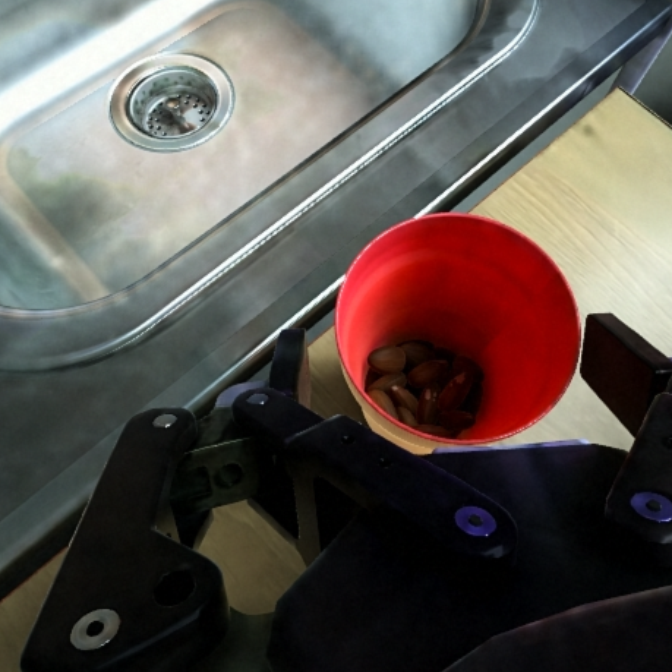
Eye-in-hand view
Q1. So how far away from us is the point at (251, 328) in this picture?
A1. 0.280 meters

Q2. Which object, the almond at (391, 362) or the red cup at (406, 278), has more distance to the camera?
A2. the almond

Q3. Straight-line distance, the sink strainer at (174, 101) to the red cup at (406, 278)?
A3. 0.418 meters

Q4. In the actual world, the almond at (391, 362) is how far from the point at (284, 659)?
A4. 0.174 meters

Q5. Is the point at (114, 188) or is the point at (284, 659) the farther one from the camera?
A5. the point at (114, 188)

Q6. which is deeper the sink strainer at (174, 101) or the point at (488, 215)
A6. the sink strainer at (174, 101)

